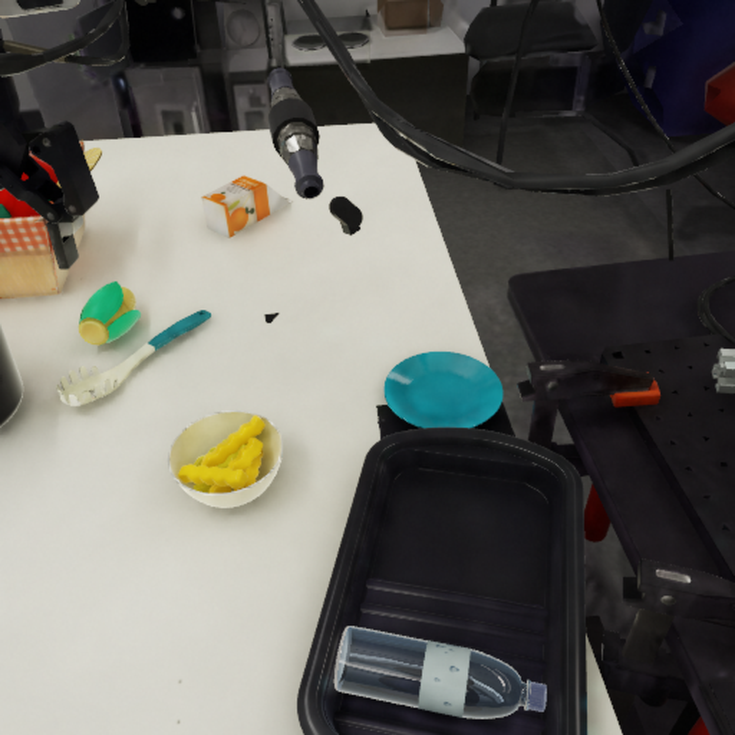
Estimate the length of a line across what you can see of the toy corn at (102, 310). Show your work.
Real size ≈ 4.3 cm
Opposite edges: (90, 298), (124, 332)
Size in pixels = √((124 - 90)² + (332 - 298)²) = 48 px
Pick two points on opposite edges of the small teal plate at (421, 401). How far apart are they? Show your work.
Real size ≈ 10.0 cm
Opposite edges: (383, 389), (502, 389)
Size in pixels = 502 - 383 = 119 px
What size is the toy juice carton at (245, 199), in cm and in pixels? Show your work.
Real size ≈ 8.5 cm
Opposite edges: (206, 222), (270, 186)
Size in pixels = √((270 - 206)² + (222 - 186)²) = 73 px
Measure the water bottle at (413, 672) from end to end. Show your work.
Real size ≈ 11.6 cm
Opposite edges: (337, 657), (546, 699)
Size in pixels = √((546 - 337)² + (699 - 657)²) = 213 px
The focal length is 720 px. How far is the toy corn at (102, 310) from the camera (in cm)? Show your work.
Distance = focal length · real size / size in pixels = 720 · 4.3 / 48 = 64.5 cm
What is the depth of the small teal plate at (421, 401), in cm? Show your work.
Distance = focal length · real size / size in pixels = 720 · 10.0 / 119 = 60.5 cm
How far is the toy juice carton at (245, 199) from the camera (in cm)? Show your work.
Distance = focal length · real size / size in pixels = 720 · 8.5 / 73 = 83.8 cm
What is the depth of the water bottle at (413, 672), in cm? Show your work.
Distance = focal length · real size / size in pixels = 720 · 11.6 / 213 = 39.2 cm
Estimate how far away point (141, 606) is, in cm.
46.7
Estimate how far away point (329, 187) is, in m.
0.911
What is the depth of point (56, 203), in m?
0.508
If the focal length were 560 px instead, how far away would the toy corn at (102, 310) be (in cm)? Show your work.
Distance = focal length · real size / size in pixels = 560 · 4.3 / 48 = 50.2 cm
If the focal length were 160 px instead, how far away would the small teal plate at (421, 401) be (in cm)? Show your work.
Distance = focal length · real size / size in pixels = 160 · 10.0 / 119 = 13.4 cm
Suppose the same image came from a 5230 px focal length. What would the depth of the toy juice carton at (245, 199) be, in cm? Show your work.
Distance = focal length · real size / size in pixels = 5230 · 8.5 / 73 = 609.0 cm
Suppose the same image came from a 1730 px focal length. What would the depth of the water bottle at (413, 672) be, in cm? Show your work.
Distance = focal length · real size / size in pixels = 1730 · 11.6 / 213 = 94.2 cm
